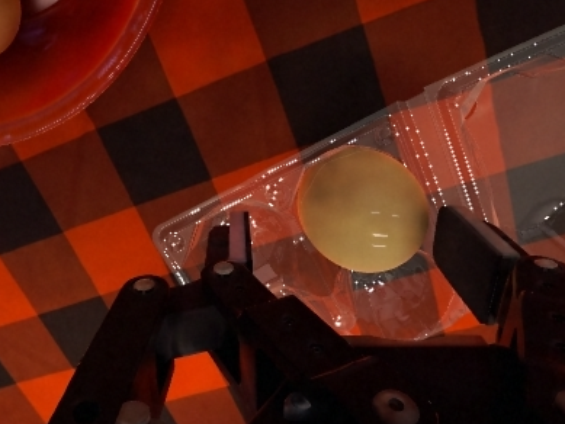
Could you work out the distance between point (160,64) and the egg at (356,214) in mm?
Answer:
104 millimetres
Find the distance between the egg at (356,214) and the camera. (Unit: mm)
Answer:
157 millimetres
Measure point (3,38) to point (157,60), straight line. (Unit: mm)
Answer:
60 millimetres
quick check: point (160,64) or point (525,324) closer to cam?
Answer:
point (525,324)
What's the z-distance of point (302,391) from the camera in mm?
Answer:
81 millimetres
